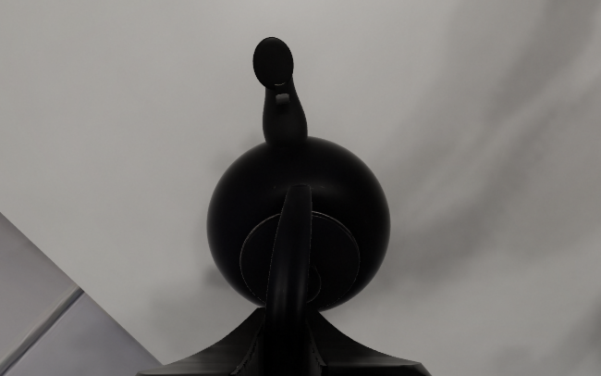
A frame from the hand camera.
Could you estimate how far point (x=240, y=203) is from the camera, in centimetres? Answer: Roughly 14.7cm from the viewpoint.
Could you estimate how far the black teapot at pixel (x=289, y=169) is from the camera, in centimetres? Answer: 14.6cm.
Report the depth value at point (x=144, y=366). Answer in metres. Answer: The camera is 0.316m from point (x=144, y=366).
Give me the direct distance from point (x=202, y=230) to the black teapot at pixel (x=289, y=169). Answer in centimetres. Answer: About 16.2cm apart.
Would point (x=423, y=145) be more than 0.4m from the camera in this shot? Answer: No.
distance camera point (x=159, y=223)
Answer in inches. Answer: Somewhere near 10.1in.
